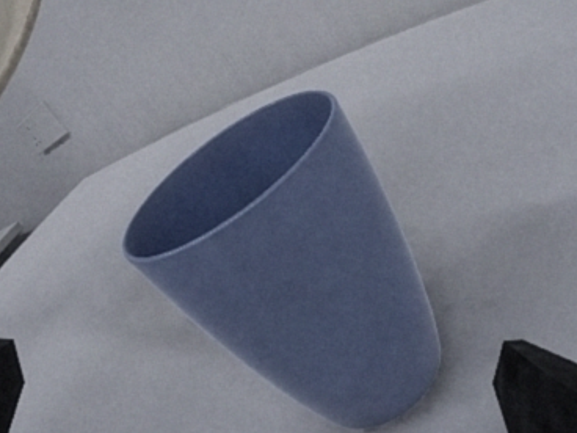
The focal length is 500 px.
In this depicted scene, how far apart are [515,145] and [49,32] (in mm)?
811

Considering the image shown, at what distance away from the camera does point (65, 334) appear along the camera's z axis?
1.356 feet

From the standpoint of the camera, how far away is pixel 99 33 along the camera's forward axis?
2.427 feet

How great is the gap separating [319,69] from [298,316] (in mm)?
523

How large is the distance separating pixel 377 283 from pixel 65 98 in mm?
920

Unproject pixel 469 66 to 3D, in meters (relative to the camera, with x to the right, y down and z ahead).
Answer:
(0.143, -0.118, 0.368)

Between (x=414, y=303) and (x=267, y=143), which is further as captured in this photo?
(x=267, y=143)

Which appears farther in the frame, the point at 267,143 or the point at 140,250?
the point at 267,143

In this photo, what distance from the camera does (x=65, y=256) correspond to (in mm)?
628

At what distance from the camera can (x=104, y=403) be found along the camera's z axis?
287mm

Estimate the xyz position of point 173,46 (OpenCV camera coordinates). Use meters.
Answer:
(-0.168, -0.252, 0.701)

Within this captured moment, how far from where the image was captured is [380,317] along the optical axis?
14.0 cm

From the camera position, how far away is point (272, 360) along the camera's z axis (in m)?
0.140

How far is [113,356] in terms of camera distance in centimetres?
32.9

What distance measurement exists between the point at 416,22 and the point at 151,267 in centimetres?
50.1

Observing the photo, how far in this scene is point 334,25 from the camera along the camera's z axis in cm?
57.7

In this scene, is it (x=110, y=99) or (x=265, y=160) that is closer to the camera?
(x=265, y=160)
